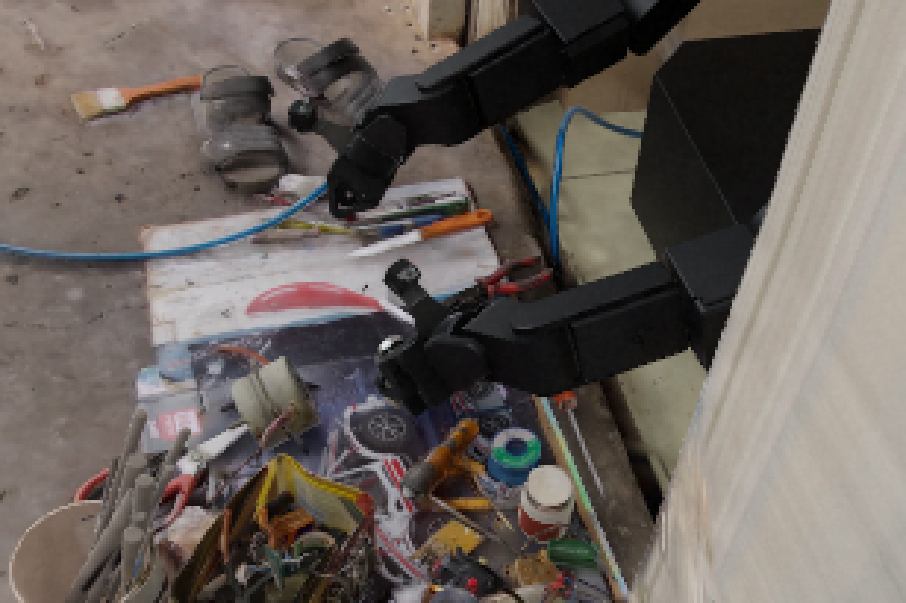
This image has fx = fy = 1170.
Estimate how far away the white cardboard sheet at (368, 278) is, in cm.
136.4
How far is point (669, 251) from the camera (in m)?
1.051
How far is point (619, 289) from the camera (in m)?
1.035
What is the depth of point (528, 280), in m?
1.360
